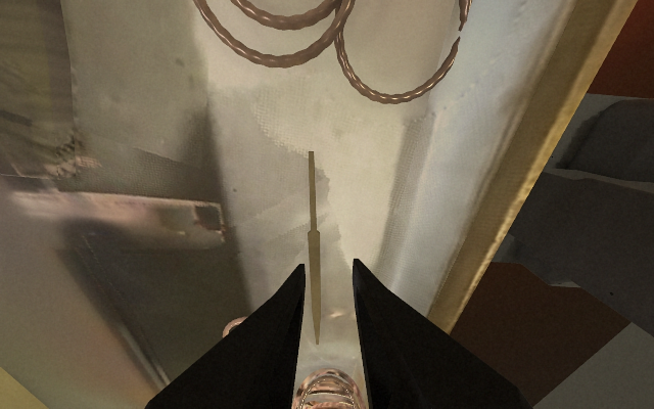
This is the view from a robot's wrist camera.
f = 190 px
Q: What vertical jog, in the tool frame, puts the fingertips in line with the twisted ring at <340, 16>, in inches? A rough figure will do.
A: The gripper's vertical error to the twisted ring at <340, 16>, expressed in its own frame, is 4 in up.
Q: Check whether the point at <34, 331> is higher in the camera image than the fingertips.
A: No.
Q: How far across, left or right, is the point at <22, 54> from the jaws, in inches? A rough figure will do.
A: It comes to 5 in to the left.
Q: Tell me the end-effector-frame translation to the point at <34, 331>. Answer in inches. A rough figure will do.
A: In the tool frame, the offset from the fingertips to the point at <34, 331> is 11 in to the left, 4 in down and 1 in forward.
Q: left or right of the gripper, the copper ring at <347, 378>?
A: My answer: right.
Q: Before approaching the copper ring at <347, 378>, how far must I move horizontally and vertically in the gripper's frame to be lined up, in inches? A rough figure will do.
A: The sideways and vertical offset from the gripper's axis to the copper ring at <347, 378> is 1 in to the right and 6 in down.
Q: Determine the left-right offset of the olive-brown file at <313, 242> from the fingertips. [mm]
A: It comes to 10 mm to the left.
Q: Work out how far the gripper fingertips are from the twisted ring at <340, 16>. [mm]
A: The fingertips are 113 mm from the twisted ring at <340, 16>.
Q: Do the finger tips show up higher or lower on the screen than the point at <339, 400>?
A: The finger tips are higher in the shot.
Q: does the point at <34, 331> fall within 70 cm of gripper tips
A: yes
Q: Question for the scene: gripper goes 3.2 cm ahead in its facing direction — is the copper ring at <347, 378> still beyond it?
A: no
